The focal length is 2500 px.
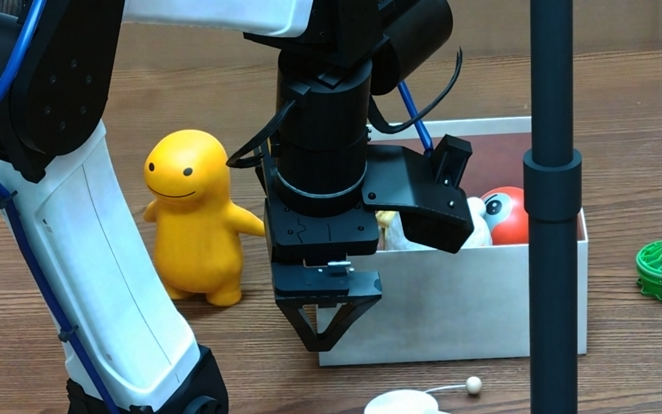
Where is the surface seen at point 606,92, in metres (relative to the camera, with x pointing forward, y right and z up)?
(2.101, 0.232, 0.096)

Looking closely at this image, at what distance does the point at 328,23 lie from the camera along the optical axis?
1446mm

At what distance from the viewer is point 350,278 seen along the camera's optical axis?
1556mm

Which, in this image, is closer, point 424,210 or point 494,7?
point 424,210

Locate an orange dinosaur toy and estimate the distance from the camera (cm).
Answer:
[182, 252], 180.1 cm

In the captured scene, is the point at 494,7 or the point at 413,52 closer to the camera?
the point at 413,52

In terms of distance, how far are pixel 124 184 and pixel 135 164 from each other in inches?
1.35

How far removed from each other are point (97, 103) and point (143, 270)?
0.440ft

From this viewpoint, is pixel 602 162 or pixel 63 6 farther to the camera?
pixel 602 162

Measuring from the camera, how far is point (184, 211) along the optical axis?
178.7 cm

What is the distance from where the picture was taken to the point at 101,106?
128.1cm

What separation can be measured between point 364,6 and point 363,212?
15.5 centimetres

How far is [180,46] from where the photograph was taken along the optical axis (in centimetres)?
217.3

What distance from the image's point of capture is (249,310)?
1.82 metres

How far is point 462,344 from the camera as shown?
1744 mm

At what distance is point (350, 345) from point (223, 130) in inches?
15.06

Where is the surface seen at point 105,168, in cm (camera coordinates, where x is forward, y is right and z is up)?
(132.4, -11.9, 2.0)

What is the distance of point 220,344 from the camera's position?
178.5cm
